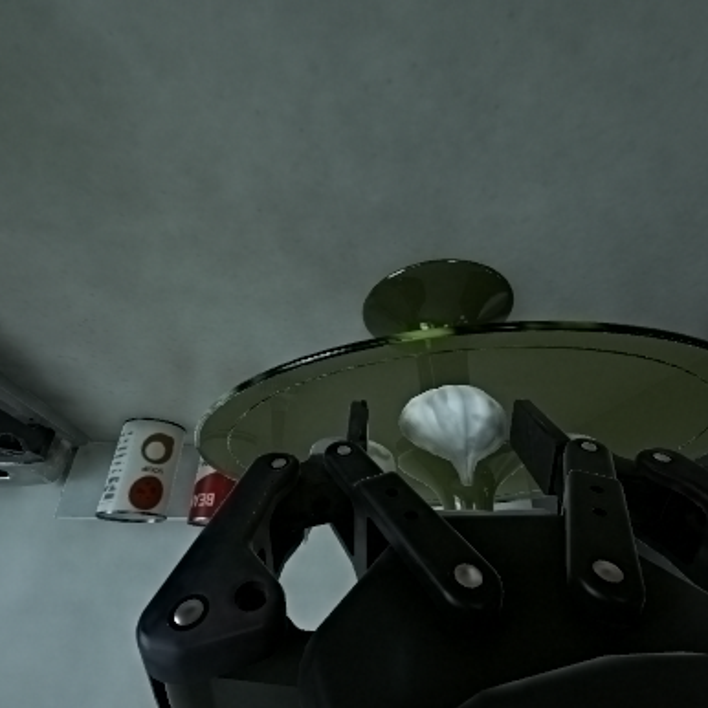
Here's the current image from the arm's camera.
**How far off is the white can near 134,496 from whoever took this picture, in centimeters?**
45.5 centimeters

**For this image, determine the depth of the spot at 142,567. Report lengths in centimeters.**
52.2 centimeters

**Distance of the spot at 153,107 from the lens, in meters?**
0.184 meters

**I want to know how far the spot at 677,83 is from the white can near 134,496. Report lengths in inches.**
21.9 inches

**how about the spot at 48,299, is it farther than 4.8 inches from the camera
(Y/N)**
Y

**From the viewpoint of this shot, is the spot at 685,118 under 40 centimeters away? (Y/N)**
Y

